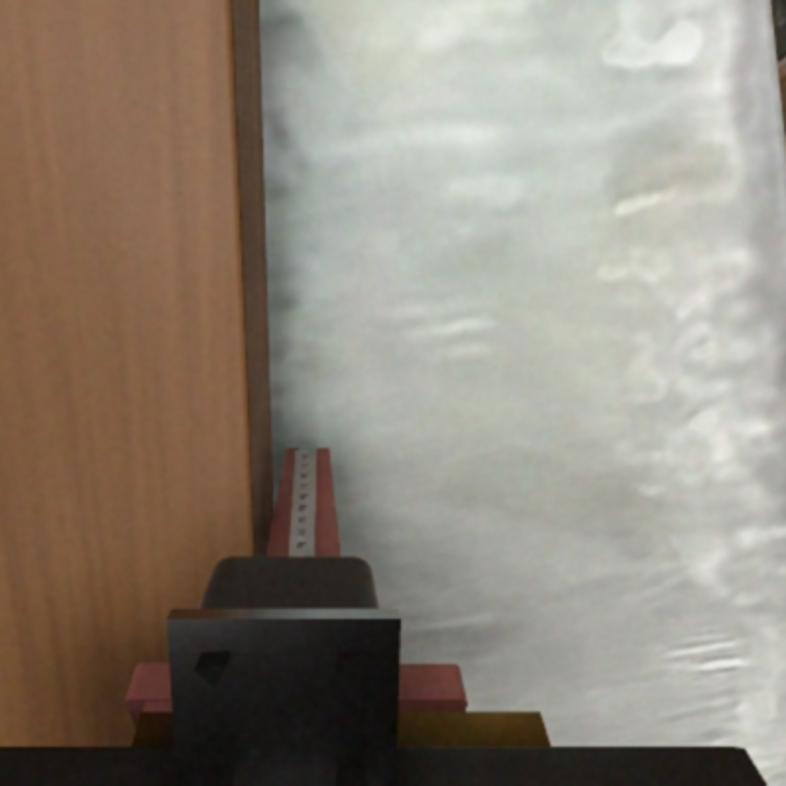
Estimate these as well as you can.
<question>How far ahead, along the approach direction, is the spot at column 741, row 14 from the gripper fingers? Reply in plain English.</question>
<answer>Estimated 51 mm.</answer>
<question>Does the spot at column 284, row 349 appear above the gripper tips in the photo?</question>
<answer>Yes.</answer>
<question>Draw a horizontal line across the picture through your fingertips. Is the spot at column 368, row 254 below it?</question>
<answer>No.</answer>
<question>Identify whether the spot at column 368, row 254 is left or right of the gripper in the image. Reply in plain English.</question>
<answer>Right, no doubt.</answer>
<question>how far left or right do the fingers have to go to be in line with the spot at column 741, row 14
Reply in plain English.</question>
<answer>Just about 116 mm to the right.</answer>
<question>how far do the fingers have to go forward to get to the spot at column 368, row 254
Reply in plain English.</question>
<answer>That'd be 30 mm.</answer>
